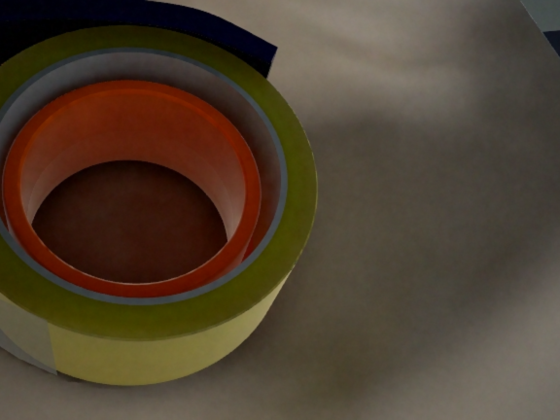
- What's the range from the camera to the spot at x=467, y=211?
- Around 26.7 centimetres.
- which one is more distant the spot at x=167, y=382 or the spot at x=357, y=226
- My answer is the spot at x=357, y=226.
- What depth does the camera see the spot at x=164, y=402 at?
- About 20.7 centimetres.
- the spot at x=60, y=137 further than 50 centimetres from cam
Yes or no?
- no
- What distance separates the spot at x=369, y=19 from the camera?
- Roughly 30.8 centimetres.
